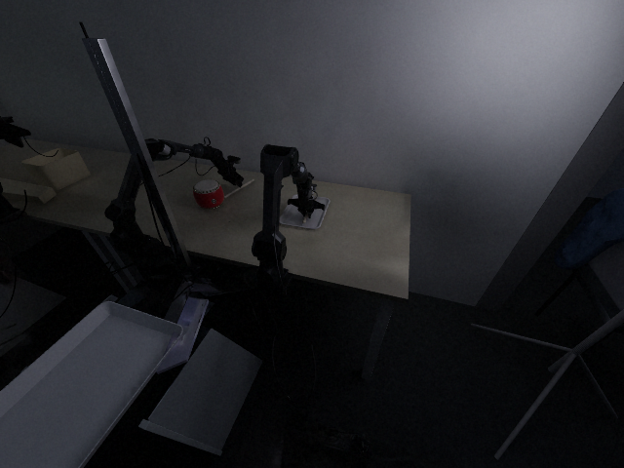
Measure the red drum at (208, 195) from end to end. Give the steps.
Real size ≈ 14.3 cm
Endpoints: (203, 180), (213, 208)
Apparent size = sqrt((213 - 203)^2 + (208 - 180)^2) = 30 px
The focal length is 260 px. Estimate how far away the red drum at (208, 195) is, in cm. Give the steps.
Depth = focal length * real size / apparent size = 260 * 14.3 / 30 = 123.9 cm
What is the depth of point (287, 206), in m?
1.269
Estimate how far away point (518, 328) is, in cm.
159.7
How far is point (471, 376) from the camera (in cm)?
138.4
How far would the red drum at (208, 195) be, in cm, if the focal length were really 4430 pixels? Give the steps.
Depth = focal length * real size / apparent size = 4430 * 14.3 / 30 = 2111.6 cm
